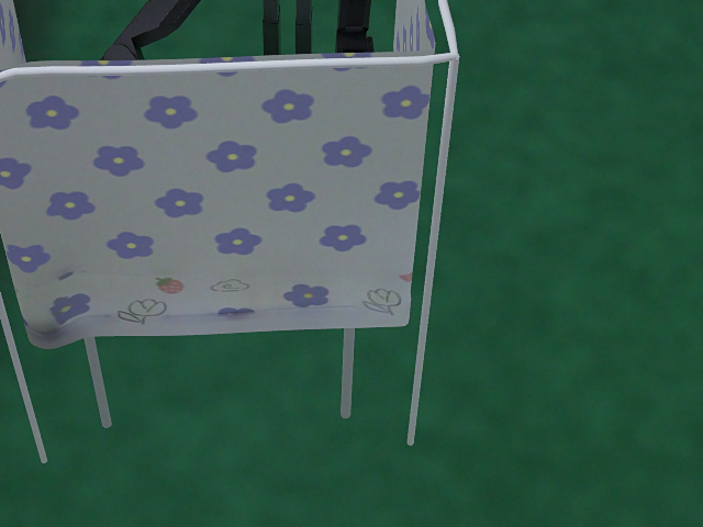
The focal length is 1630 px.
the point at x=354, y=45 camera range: 4.66 metres
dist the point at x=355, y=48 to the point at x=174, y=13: 0.58 metres
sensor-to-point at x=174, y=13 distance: 4.35 metres
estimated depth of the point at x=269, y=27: 4.72 metres
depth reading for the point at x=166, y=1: 4.35 metres
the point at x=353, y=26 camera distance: 4.55 metres
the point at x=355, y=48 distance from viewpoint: 4.66 metres
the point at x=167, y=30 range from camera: 4.39 metres
